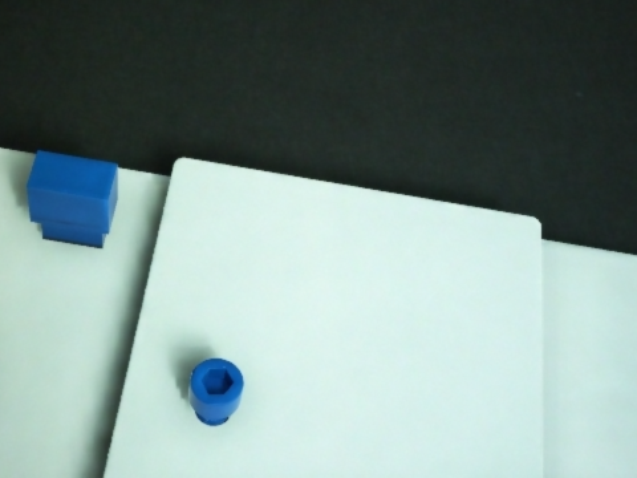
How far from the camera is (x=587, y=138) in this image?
15.07 inches

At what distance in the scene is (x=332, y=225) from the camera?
1.063ft

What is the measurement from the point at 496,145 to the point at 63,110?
0.448ft

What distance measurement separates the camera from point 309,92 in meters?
0.38

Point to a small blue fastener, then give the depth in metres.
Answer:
(214, 383), 0.281 metres

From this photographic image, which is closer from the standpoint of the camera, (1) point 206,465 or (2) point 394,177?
(1) point 206,465

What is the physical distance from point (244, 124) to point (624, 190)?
122 millimetres

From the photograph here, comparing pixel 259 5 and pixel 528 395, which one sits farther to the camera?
pixel 259 5

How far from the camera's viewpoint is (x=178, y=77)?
373 millimetres

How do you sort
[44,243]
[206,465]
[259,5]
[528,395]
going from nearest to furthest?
[206,465] < [528,395] < [44,243] < [259,5]

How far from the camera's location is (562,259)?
0.34 meters

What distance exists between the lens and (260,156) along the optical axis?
0.36 meters

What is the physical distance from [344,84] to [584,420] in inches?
5.29

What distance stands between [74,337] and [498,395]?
0.365 ft

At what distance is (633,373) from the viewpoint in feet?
1.07

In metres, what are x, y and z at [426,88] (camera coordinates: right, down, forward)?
(0.036, -0.049, 0.385)

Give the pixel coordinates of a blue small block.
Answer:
(63,198)

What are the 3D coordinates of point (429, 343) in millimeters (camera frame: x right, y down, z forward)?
(29, 27, 307)

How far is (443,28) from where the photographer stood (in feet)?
1.32
